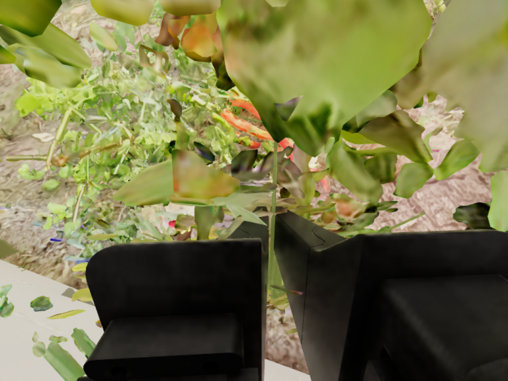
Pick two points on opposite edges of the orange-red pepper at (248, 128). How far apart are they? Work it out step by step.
Real size: about 9.9 cm
Edges: (220, 113), (269, 139)
Apparent size = sqrt((269 - 220)^2 + (139 - 113)^2) = 55 px
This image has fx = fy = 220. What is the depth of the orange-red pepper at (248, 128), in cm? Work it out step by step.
Distance = focal length * real size / apparent size = 220 * 9.9 / 55 = 39.6 cm
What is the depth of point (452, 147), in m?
0.071
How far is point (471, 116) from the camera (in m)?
0.064
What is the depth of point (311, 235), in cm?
6.8
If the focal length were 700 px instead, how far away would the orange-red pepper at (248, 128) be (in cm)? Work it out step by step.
Distance = focal length * real size / apparent size = 700 * 9.9 / 55 = 126.0 cm
